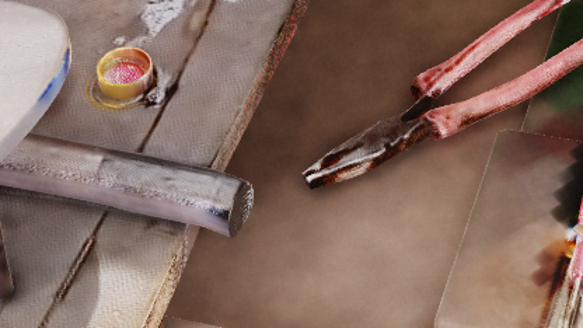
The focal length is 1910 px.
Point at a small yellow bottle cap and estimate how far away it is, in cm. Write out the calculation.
Location: (115, 74)
Opposite edges: (98, 79), (152, 65)
Size in the image = √((152 - 98)² + (79 - 65)²) = 56 px
True size ≈ 3.3 cm
Depth = focal length × true size / size in the image = 1910 × 3.3 / 56 = 112.6 cm
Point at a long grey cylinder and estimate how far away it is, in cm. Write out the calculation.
Location: (58, 166)
Opposite edges: (117, 207), (130, 151)
Size in the image = √((130 - 117)² + (207 - 151)²) = 57 px
True size ≈ 3.1 cm
Depth = focal length × true size / size in the image = 1910 × 3.1 / 57 = 103.9 cm
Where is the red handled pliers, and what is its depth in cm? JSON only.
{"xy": [344, 161], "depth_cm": 119.9}
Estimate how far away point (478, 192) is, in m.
1.154
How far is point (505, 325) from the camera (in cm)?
107.4
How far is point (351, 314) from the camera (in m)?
1.127
